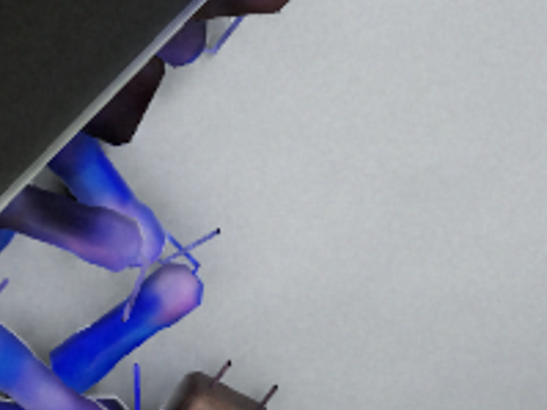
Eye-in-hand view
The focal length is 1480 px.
**Question:** From the camera, how far is the surface at (355, 378)? A rough figure will do. Tell me briefly.
**Answer:** 0.15 m, roughly.

**Question:** Straight-line distance, the surface at (416, 306) to the surface at (355, 378)? A rough figure will do. Tell me briefly.
**Answer:** About 0.01 m, straight-line.

**Question:** Estimate depth: the surface at (416, 306). A rough figure will do. Answer in a sentence.
**Answer:** The depth is 0.15 m.

**Question:** Where along the depth axis is the surface at (435, 268), counting from the camera? A rough figure will do. Answer in a sentence.
**Answer:** That's 0.15 m.

**Question:** How far does the surface at (295, 392) lie from the point of view of this shot? A rough figure will do. Answer in a sentence.
**Answer:** That's 0.15 m.

**Question:** Need depth of the surface at (298, 105) from the camera. A rough figure will do. Answer in a sentence.
**Answer:** It's about 0.14 m away.

